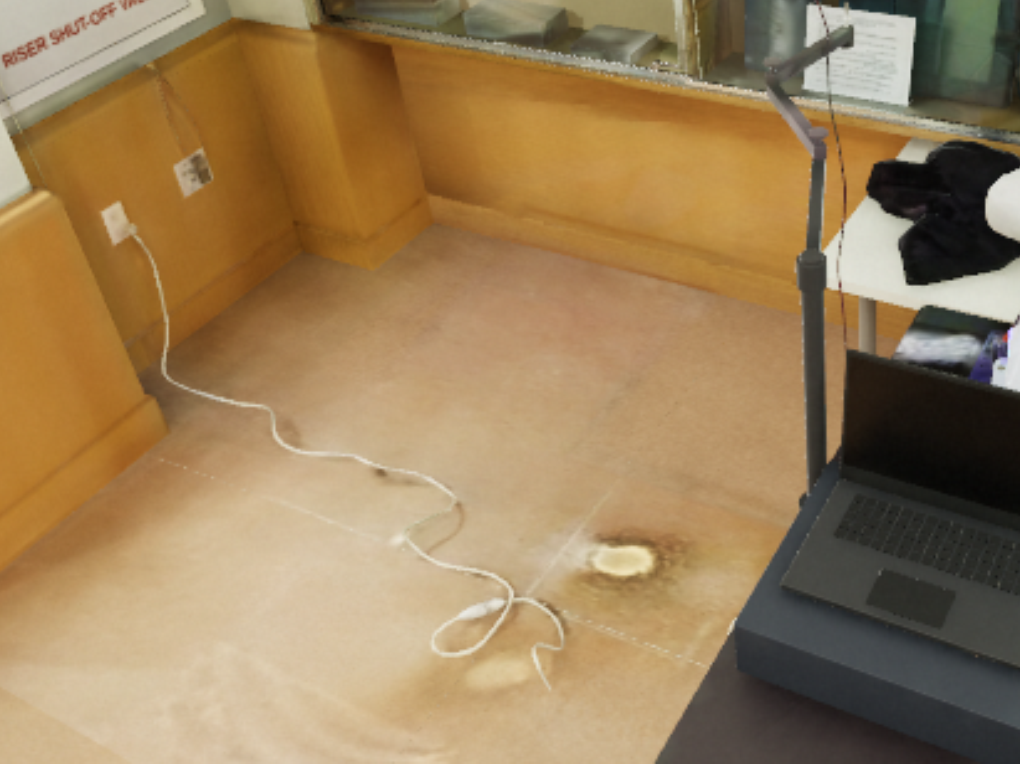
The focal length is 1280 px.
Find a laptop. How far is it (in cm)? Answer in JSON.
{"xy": [981, 554], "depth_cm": 182.2}
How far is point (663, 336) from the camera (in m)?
3.898
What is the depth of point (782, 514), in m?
3.240
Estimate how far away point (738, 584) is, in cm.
306.6
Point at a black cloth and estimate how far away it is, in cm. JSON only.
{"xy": [959, 182], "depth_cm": 278.3}
